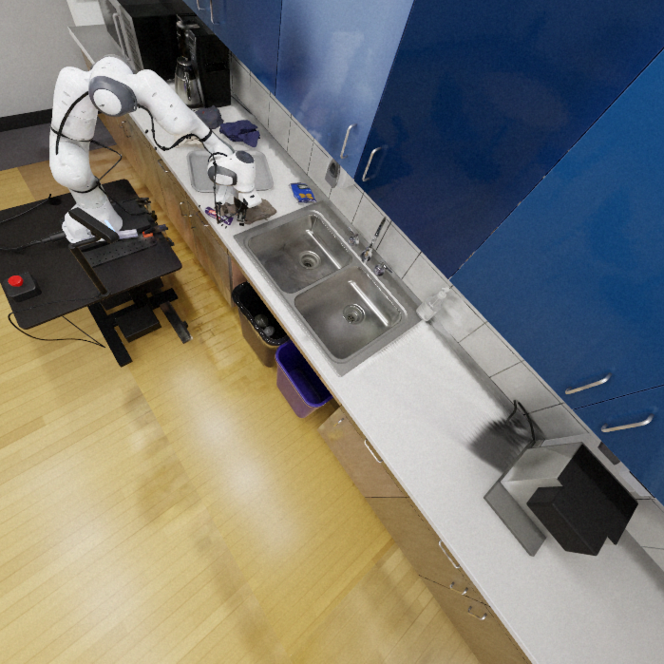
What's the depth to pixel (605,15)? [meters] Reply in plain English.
From where the picture was taken, pixel (605,15) is about 0.5 m away.
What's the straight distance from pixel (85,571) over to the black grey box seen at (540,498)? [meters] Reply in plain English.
A string stretched from pixel (85,571) to the black grey box seen at (540,498) would measure 2.0 m.
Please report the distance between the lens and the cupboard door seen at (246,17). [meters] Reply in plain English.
From where the picture was taken, the cupboard door seen at (246,17) is about 1.1 m away.
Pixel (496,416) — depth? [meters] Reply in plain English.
The image puts pixel (496,416) at a depth of 1.5 m.
